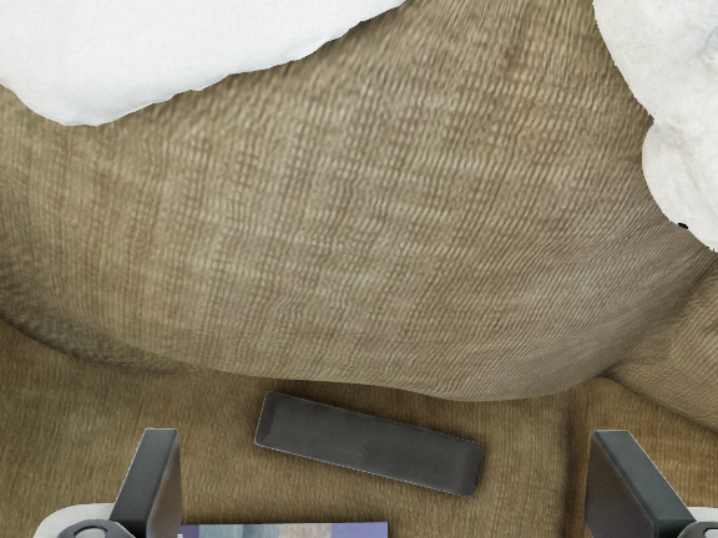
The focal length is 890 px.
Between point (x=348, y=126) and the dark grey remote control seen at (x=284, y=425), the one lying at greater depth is the dark grey remote control seen at (x=284, y=425).
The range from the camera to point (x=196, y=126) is 44.8 cm.
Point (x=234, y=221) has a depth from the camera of 49.0 cm.
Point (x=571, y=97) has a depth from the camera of 44.0 cm.
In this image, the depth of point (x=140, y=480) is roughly 16.1 cm.
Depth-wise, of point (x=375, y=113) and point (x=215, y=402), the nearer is point (x=375, y=113).
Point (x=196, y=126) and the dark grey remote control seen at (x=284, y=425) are 32.4 cm apart.
